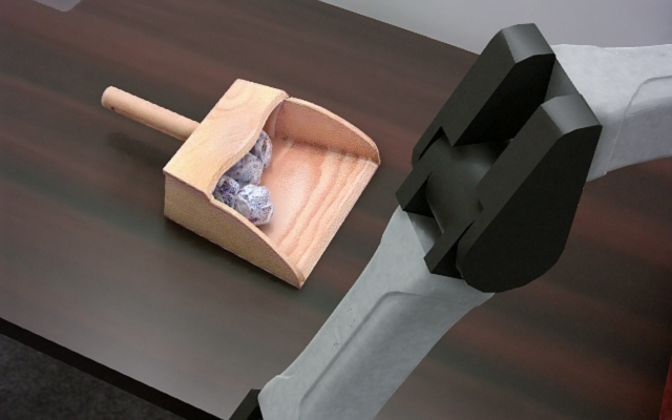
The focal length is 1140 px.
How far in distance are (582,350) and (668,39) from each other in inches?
52.28

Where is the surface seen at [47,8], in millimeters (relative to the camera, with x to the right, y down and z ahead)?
(-347, -242, 1369)

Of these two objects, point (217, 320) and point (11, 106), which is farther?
point (11, 106)

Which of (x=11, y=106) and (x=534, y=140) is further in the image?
(x=11, y=106)

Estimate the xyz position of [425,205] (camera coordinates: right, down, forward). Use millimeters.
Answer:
(54, -3, 682)

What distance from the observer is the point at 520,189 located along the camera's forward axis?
59.7 centimetres

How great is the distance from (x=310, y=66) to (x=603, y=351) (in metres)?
0.49

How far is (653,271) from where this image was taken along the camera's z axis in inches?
44.96

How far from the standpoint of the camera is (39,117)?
1230 millimetres

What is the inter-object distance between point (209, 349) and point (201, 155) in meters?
0.20

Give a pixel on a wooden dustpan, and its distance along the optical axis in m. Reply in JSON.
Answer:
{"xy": [337, 175], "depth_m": 1.196}

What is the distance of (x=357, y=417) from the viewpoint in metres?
0.75

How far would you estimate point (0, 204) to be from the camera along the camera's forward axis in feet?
3.72

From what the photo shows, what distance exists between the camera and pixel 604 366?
105.0cm

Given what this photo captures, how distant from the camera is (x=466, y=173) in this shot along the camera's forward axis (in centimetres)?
64.1

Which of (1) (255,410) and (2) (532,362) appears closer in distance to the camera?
(1) (255,410)

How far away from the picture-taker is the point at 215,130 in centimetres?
114.3

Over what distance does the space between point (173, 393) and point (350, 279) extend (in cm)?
21.1
